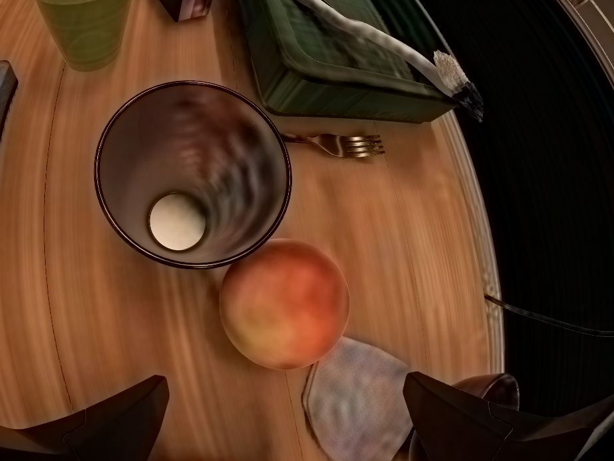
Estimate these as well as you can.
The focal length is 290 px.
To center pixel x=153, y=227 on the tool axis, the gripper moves 8.5 cm left and 4.7 cm up.
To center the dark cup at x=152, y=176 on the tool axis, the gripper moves 7.6 cm left and 7.9 cm up.
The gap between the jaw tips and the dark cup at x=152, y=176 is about 13.3 cm.
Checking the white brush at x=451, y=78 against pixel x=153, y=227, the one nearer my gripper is pixel x=153, y=227.
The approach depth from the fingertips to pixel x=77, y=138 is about 9.4 cm.
